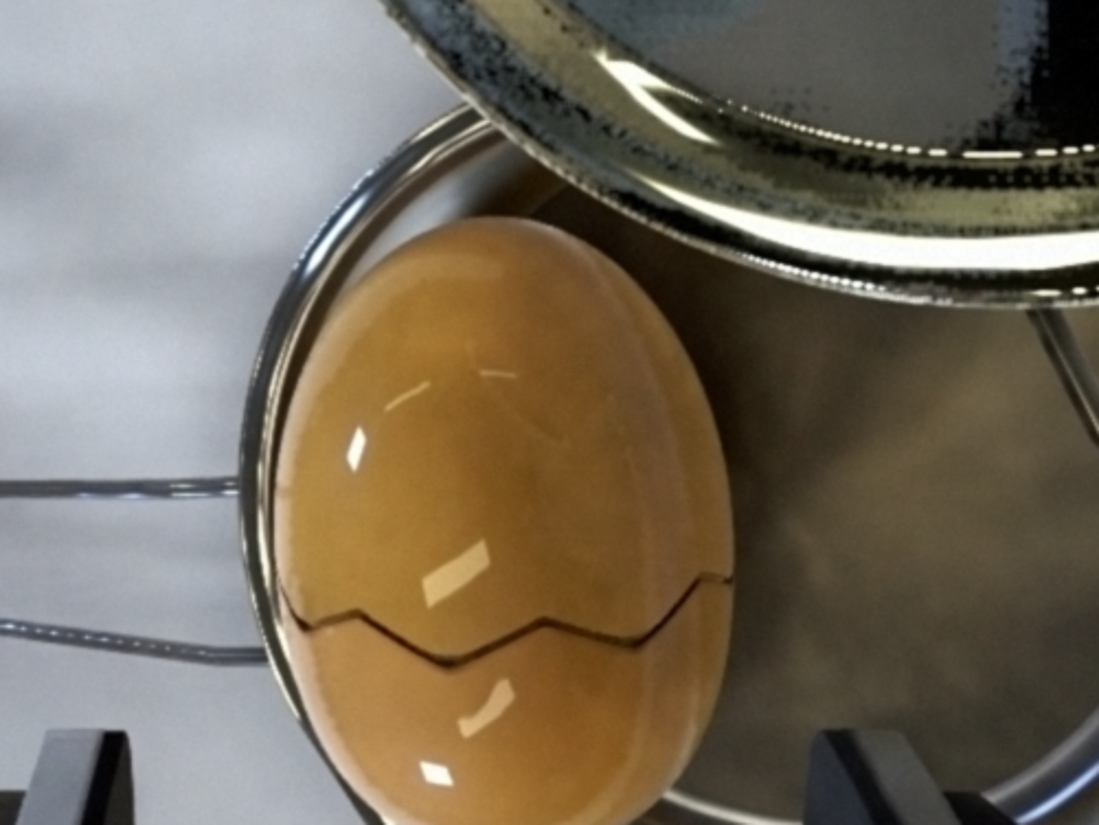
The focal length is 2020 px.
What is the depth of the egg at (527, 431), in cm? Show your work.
True size: about 4.0 cm
Edge pixels: (279, 459), (710, 412)
Apparent size = sqrt((710 - 279)^2 + (459 - 412)^2) = 434 px
Depth = focal length * true size / apparent size = 2020 * 4.0 / 434 = 18.6 cm
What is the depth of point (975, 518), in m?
0.20
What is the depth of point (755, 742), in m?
0.22
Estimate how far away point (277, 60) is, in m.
0.22
